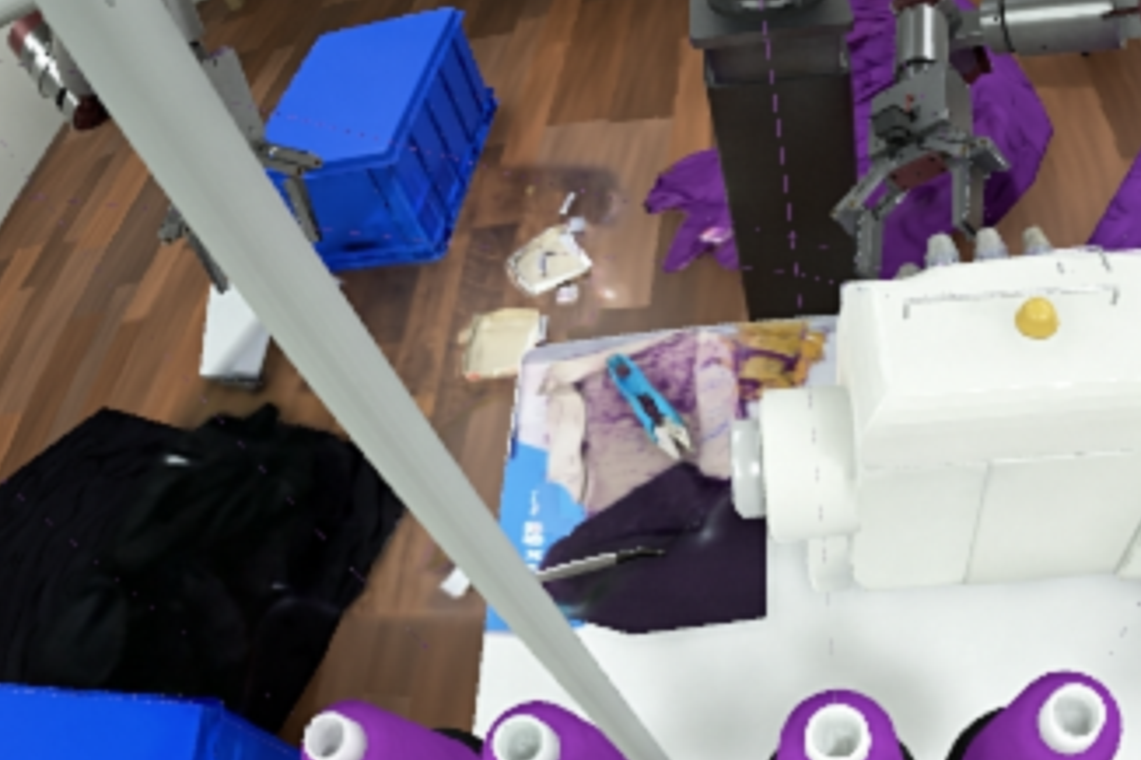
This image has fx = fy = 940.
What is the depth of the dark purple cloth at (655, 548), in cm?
74.5
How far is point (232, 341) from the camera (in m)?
2.05
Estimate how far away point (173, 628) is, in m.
1.39
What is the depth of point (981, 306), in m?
0.51
